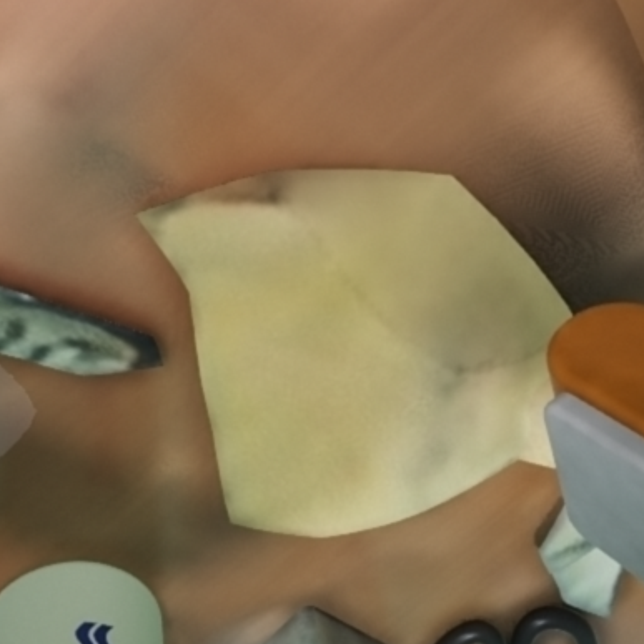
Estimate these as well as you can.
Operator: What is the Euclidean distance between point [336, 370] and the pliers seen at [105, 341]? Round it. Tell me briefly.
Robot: The Euclidean distance from point [336, 370] to the pliers seen at [105, 341] measures 3 inches.
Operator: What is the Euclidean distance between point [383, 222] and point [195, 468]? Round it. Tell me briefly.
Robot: The Euclidean distance from point [383, 222] to point [195, 468] measures 4 inches.
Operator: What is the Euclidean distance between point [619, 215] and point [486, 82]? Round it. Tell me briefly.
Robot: The Euclidean distance from point [619, 215] to point [486, 82] measures 3 inches.
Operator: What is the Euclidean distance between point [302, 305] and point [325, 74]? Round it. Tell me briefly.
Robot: The Euclidean distance from point [302, 305] to point [325, 74] measures 3 inches.
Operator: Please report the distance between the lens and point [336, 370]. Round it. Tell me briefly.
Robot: In this image, the depth of point [336, 370] is roughly 12 inches.
